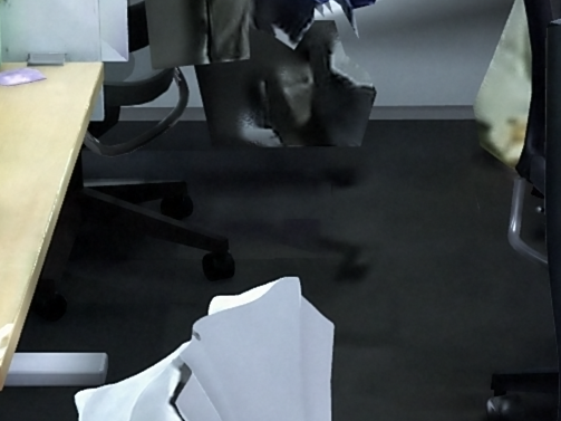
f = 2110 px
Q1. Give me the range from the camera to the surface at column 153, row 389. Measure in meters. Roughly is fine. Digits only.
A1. 1.9

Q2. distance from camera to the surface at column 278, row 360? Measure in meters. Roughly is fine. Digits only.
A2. 2.0

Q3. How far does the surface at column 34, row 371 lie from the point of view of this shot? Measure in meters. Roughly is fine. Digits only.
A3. 3.9

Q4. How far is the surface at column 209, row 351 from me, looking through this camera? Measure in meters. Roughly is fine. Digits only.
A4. 1.9

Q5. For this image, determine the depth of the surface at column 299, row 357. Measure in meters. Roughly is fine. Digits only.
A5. 2.0

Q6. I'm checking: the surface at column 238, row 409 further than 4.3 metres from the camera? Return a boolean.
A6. false

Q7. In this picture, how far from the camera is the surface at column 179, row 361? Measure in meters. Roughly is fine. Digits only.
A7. 1.9

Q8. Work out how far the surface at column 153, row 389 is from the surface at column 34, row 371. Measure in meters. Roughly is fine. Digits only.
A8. 2.0

